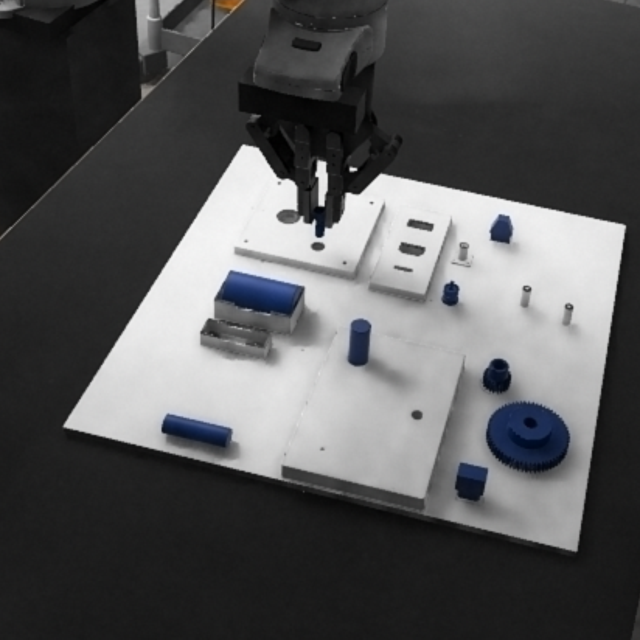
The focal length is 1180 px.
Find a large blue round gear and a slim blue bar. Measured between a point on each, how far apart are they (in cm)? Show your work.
Large blue round gear: pixel (533, 431), depth ~ 88.3 cm
Slim blue bar: pixel (207, 437), depth ~ 86.0 cm
Gap across the image ~ 23.9 cm
Depth gap = 88.3 - 86.0 = 2.3 cm
Total distance = sqrt(gap across the image**2 + depth gap**2) = sqrt(23.9**2 + 2.3**2) = 24.0 cm
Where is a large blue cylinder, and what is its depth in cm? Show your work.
Position in the image: (264, 300)
Opposite edges: (223, 286), (294, 301)
Apparent size = sqrt((294 - 223)**2 + (301 - 286)**2) = 73 px
Real size ~ 6.0 cm
Depth = focal length * real size / apparent size = 1180 * 6.0 / 73 = 97.0 cm
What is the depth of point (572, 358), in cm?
97.8
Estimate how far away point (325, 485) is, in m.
0.845
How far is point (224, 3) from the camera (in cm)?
275.3
